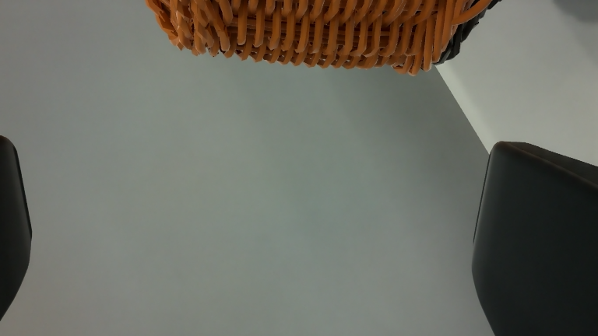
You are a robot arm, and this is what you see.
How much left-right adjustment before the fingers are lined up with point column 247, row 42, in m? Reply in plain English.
The TCP must translate sideways to align with point column 247, row 42, by 0.012m left.
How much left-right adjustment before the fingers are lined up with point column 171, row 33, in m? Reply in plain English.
The TCP must translate sideways to align with point column 171, row 33, by 0.040m left.
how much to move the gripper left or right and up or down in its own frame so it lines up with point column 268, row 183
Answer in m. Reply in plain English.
The sideways and vertical offset from the gripper's axis to point column 268, row 183 is 0.014m left and 0.140m down.
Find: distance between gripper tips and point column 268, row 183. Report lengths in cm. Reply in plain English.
The gap between the jaw tips and point column 268, row 183 is about 31.4cm.
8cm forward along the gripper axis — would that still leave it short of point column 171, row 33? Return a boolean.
true
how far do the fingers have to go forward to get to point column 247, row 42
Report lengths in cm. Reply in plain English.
To be level with point column 247, row 42, the gripper must still advance 13.1cm.
